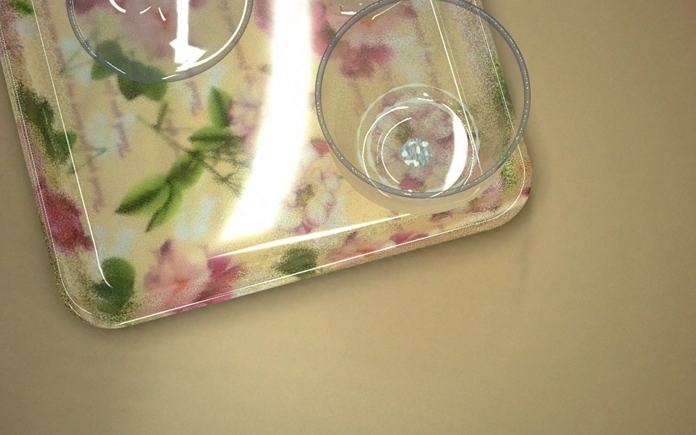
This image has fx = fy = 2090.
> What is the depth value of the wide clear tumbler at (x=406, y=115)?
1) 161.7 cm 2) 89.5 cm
2
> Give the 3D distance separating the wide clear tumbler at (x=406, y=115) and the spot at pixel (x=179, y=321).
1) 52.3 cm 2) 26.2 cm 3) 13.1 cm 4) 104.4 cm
3
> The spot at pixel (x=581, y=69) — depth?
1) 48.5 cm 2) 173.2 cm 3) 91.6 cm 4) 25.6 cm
3
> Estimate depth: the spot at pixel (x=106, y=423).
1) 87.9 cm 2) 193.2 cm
1
